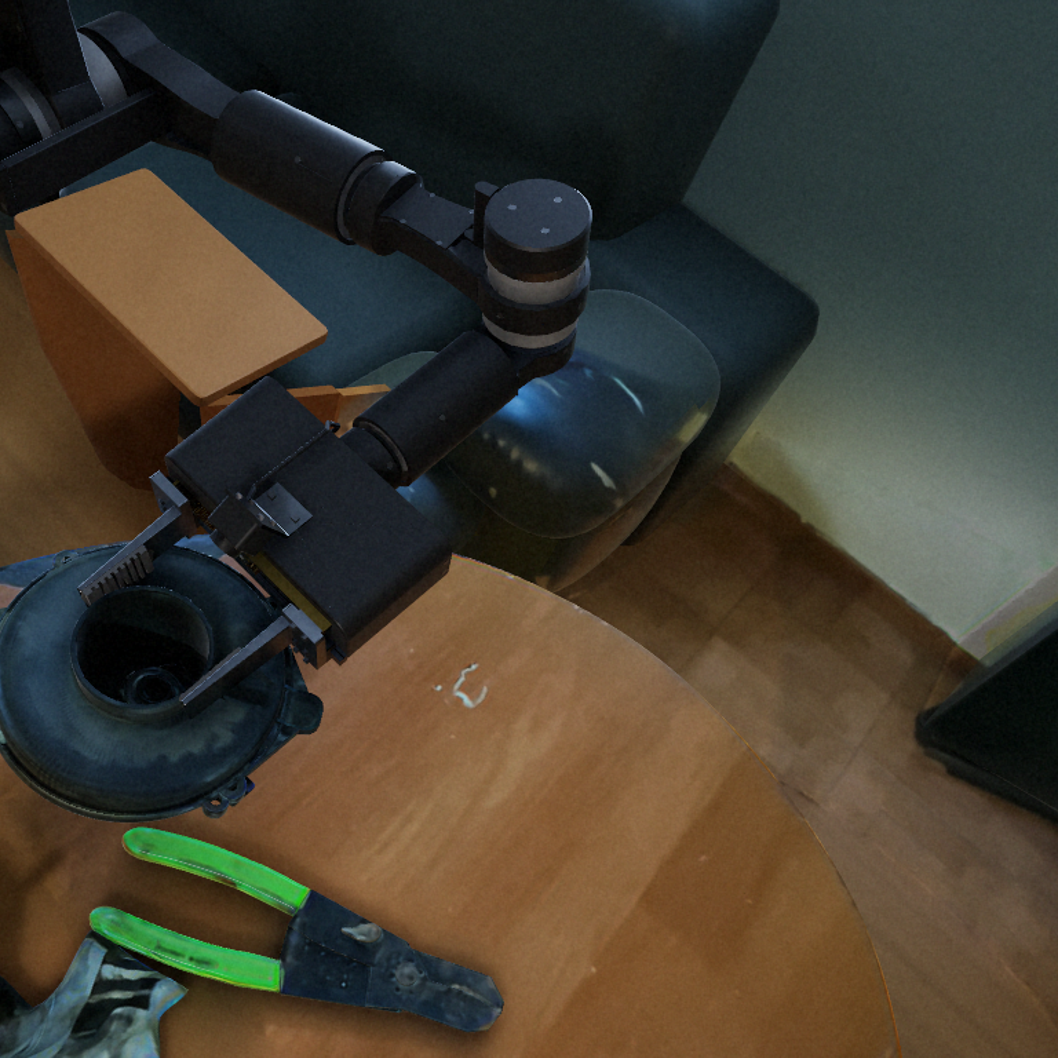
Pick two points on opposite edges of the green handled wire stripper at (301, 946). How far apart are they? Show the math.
Real size ~ 5.4 cm
Endpoints: (283, 994), (322, 895)
Size in pixels = sqrt((322 - 283)**2 + (994 - 895)**2) = 106 px
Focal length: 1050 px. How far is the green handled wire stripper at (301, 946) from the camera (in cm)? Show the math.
Depth = focal length * real size / size in pixels = 1050 * 5.4 / 106 = 53.5 cm
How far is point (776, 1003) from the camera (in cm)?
60.4
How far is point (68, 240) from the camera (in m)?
1.37
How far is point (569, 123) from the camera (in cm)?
158.2
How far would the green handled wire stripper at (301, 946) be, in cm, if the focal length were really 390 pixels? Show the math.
Depth = focal length * real size / size in pixels = 390 * 5.4 / 106 = 19.9 cm
